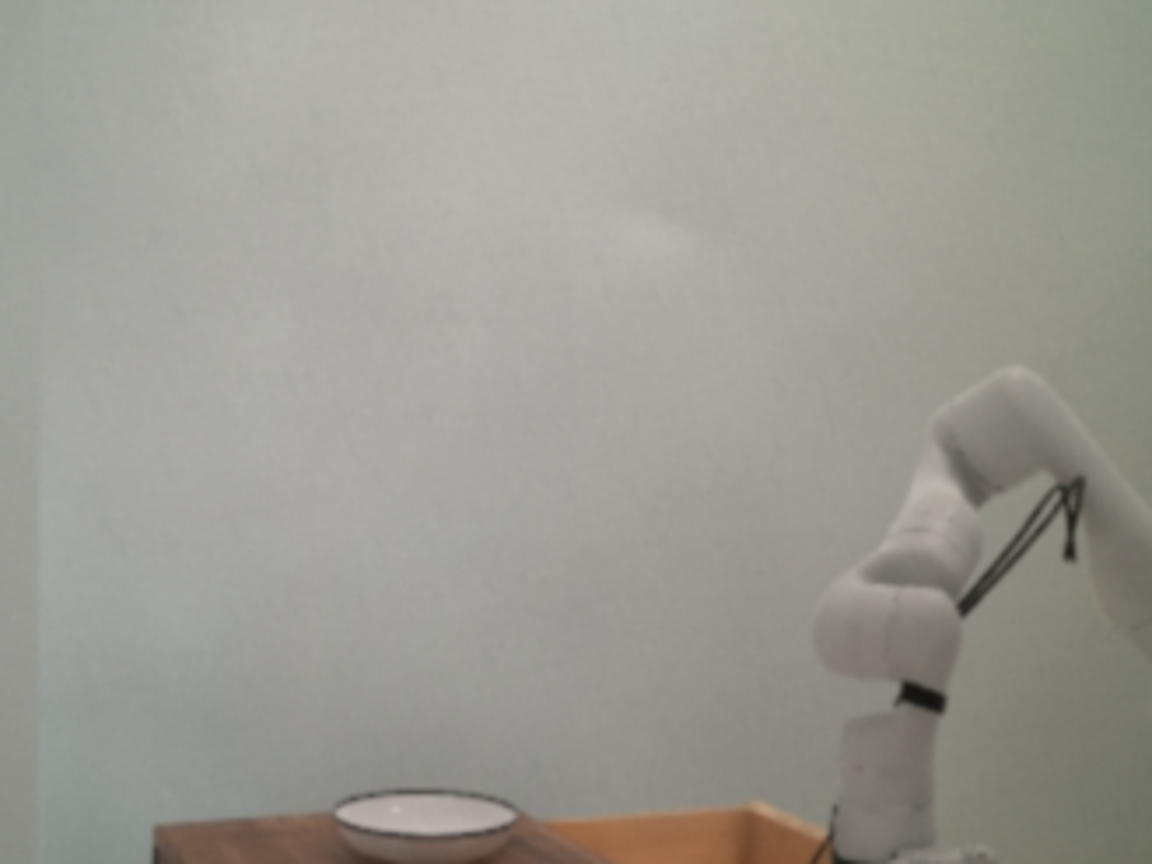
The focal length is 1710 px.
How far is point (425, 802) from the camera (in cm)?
170.7
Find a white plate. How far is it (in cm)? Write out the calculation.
Position in the image: (449, 816)
Edges: (340, 827), (514, 827)
Apparent size = 514 - 340 = 174 px
Physical size ≈ 16.0 cm
Depth = focal length × physical size / apparent size = 1710 × 16.0 / 174 = 157.2 cm
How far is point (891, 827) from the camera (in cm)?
121.4
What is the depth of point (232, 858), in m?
1.578
